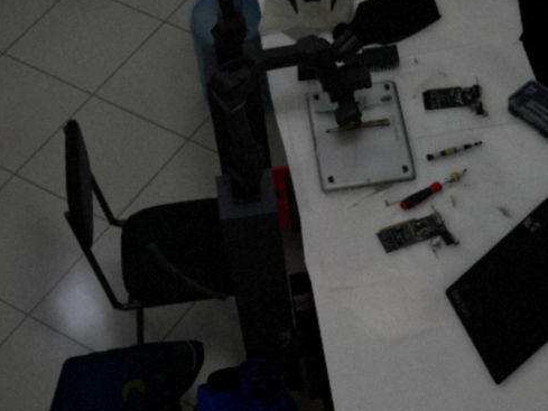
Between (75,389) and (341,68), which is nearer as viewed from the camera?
(341,68)

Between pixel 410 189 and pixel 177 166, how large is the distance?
1.35 meters

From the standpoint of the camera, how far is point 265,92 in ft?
15.58

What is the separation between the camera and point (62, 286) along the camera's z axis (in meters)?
4.45

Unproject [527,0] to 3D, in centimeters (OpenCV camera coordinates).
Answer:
(67.2, -54.4, 389.9)

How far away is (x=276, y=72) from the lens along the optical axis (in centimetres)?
381.6

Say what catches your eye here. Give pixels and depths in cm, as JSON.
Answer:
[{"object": "silver laptop", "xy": [377, 146], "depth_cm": 359.8}, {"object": "black cloth", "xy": [407, 6], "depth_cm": 391.4}, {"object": "flat black box", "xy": [504, 329], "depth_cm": 323.3}, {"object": "black graphics card", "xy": [403, 235], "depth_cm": 343.2}]

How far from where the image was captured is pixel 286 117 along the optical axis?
3713 millimetres

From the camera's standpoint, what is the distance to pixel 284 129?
12.097ft

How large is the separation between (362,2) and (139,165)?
3.664 feet

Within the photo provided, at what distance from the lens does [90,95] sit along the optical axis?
4.95 metres

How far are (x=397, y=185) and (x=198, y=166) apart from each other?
1.29m

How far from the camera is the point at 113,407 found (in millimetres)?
3703

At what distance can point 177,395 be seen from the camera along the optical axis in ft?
12.32

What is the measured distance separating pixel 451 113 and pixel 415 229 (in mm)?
380

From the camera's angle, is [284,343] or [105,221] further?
[105,221]

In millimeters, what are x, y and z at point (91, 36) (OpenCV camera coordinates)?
(-637, -590, 5132)

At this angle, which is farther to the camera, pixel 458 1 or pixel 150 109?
pixel 150 109
